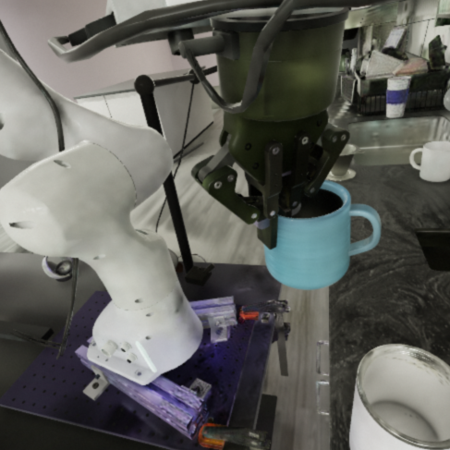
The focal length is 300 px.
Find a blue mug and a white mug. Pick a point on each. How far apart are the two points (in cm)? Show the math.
Blue mug: at (308, 260), depth: about 26.7 cm
White mug: at (439, 157), depth: about 78.9 cm
Gap across the image: about 50.6 cm
Depth gap = 78.9 - 26.7 = 52.2 cm
Total distance = sqrt(gap across the image^2 + depth gap^2) = sqrt(50.6^2 + 52.2^2) = 72.7 cm
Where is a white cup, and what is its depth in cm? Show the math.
Pixel: (400, 96)
Opposite edges: (394, 118), (400, 76)
Size in the image = sqrt((400 - 394)^2 + (118 - 76)^2) = 42 px
True size: about 17.8 cm
Distance = focal length * true size / size in the image = 300 * 17.8 / 42 = 127.1 cm
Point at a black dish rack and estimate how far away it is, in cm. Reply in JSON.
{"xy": [370, 81], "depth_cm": 138.7}
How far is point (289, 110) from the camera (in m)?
0.17
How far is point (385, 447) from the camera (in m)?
0.26
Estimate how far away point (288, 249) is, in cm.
26.7
